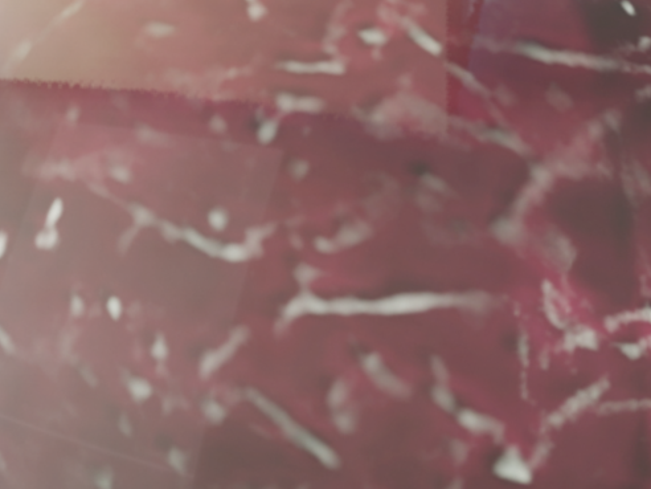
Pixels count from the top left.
(1) What is the Euclidean distance between the surface at (426, 477) and the surface at (421, 267)?
Options: 3.3 cm | 0.8 cm | 1.6 cm | 0.4 cm
Solution: 3.3 cm
(2) what depth is the surface at (437, 431) at
Options: 10.1 cm | 6.4 cm
Solution: 10.1 cm
(3) the depth at the surface at (426, 477)?
Options: 9.9 cm | 17.5 cm | 5.7 cm | 30.7 cm
Solution: 9.9 cm
(4) Using depth, how far is the surface at (111, 306) from the surface at (211, 472)?
Options: 0.5 cm | 1.8 cm | 1.0 cm | 3.4 cm
Solution: 3.4 cm
(5) Compute the depth of the surface at (111, 306) in camera coordinates.
Options: 7.2 cm | 19.2 cm | 11.7 cm | 4.4 cm
Solution: 11.7 cm
(6) Could you estimate how far the surface at (211, 472) is from the camera?
Options: 29.7 cm | 6.3 cm | 17.7 cm | 10.5 cm
Solution: 10.5 cm
(7) From the viewpoint of this shot, is the surface at (218, 150) under 30 cm away?
Options: Yes | No
Solution: Yes
(8) Range to the surface at (421, 267)?
Options: 11.0 cm | 6.4 cm
Solution: 11.0 cm
